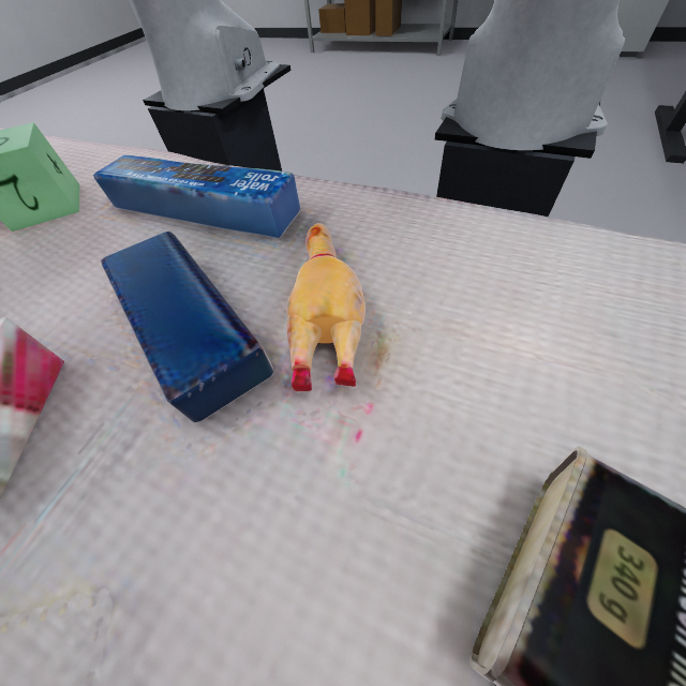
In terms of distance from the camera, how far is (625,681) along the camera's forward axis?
9.5 centimetres

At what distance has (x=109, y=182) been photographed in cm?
33.7

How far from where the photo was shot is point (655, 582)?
0.352ft

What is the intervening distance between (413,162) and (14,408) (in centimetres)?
198.5

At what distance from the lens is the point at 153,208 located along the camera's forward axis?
343mm

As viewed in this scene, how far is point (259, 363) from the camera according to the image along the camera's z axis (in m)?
0.20

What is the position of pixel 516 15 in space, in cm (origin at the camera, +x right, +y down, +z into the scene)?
(16.2, -30.6, 31.2)

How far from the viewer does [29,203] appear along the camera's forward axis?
349mm

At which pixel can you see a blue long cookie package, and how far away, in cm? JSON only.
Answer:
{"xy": [194, 191], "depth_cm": 30.3}

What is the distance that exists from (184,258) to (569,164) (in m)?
0.40

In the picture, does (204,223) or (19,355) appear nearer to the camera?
(19,355)

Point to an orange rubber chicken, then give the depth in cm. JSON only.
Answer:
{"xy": [339, 315], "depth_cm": 20.9}

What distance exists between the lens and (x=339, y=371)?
198mm

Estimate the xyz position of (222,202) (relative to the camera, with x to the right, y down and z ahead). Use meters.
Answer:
(-0.108, -0.127, 0.300)

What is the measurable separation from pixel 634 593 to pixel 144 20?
2.416 ft

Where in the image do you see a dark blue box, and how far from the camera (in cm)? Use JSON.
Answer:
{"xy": [207, 373], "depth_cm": 18.8}

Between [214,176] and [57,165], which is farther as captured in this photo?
[57,165]

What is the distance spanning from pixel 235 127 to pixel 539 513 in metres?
0.66

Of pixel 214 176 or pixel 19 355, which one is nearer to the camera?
pixel 19 355

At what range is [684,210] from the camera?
1.39 m
